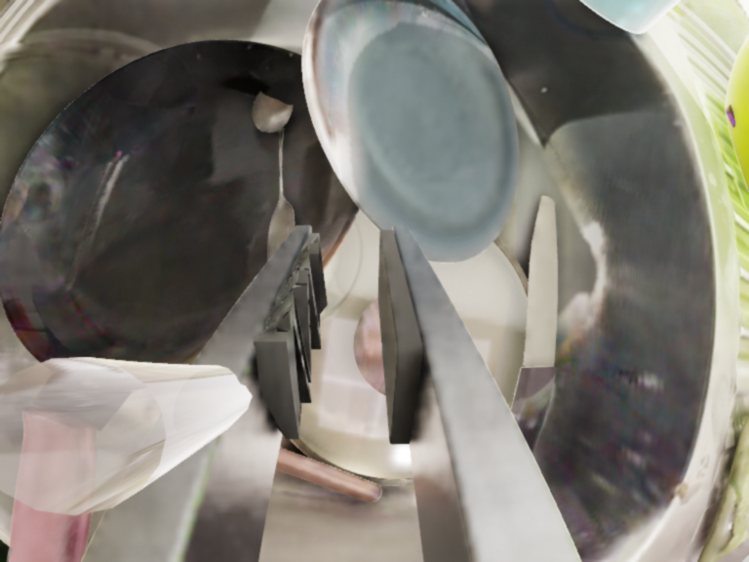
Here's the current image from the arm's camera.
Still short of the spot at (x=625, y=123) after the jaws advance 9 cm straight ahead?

Yes

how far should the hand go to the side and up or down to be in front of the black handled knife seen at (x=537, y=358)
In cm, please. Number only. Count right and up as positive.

+11.4, -9.8

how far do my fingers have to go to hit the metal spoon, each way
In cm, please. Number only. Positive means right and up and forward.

-6.8, +4.6, +16.5

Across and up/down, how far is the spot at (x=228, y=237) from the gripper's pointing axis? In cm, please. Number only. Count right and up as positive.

-7.3, -2.2

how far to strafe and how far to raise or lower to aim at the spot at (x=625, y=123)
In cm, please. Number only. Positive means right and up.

+18.1, +5.6

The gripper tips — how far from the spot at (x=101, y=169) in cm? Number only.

22.8

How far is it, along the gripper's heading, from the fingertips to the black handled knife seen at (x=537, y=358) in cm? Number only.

7.5

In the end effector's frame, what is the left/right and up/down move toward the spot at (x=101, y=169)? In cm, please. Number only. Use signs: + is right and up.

-18.8, +2.7

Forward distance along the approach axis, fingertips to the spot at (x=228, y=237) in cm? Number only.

9.3

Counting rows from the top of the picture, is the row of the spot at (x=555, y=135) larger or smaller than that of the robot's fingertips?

Smaller

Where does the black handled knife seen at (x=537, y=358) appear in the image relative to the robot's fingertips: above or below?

Below

